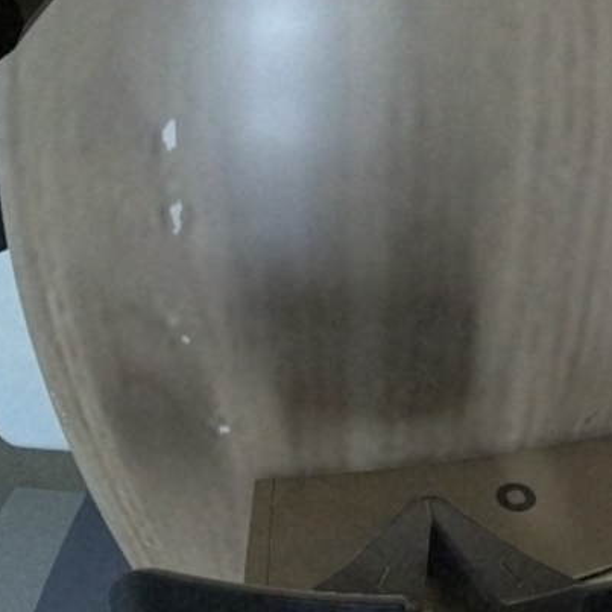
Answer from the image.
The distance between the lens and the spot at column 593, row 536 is 94 mm.
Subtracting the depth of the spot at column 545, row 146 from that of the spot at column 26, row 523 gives 1019 mm.
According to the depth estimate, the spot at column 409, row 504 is 87 mm from the camera.
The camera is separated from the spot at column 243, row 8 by 93 mm.
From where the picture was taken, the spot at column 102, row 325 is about 125 mm away.
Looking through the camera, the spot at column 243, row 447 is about 139 mm away.
